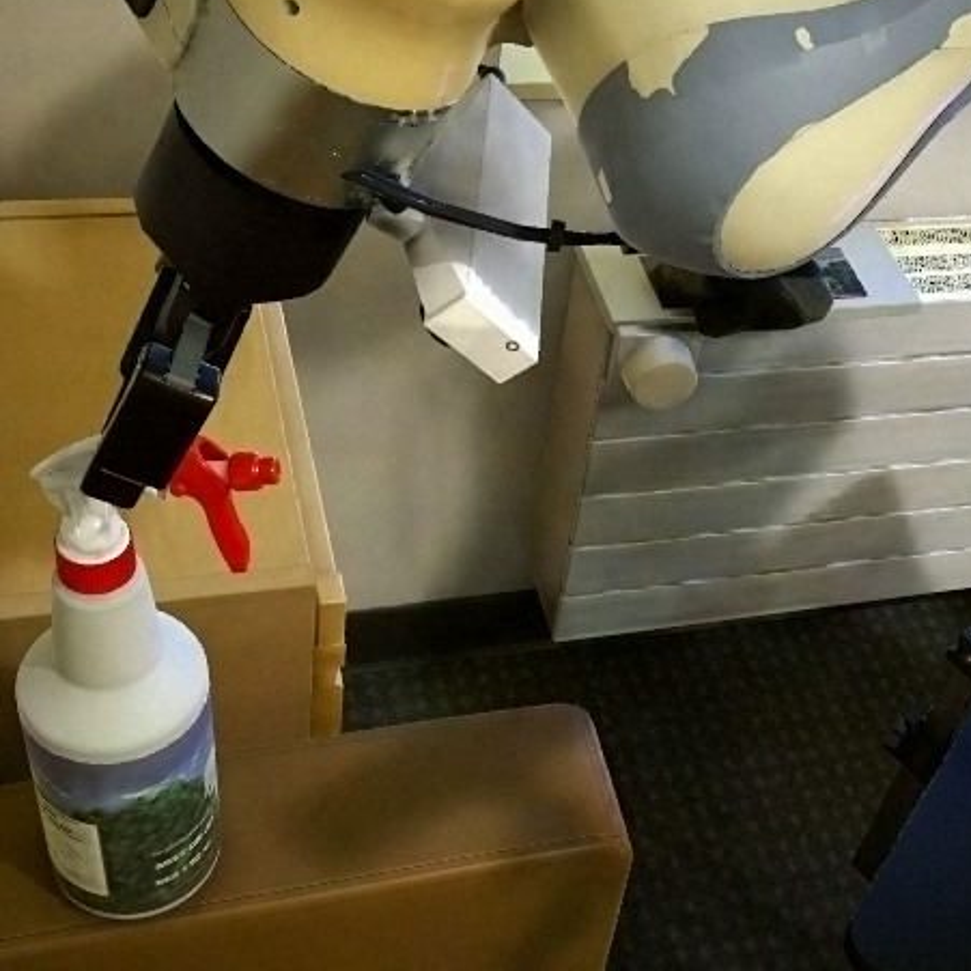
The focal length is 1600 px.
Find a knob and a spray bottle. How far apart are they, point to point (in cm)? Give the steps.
Knob: at (644, 367), depth ≈ 138.5 cm
Spray bottle: at (132, 683), depth ≈ 72.3 cm
Gap across the image ≈ 27.8 cm
Depth gap = 138.5 - 72.3 = 66.2 cm
Total distance = √(gap across the image² + depth gap²) = √(27.8² + 66.2²) = 71.8 cm
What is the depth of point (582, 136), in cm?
50.4
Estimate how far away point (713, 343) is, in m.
1.45
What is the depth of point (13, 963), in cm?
81.4
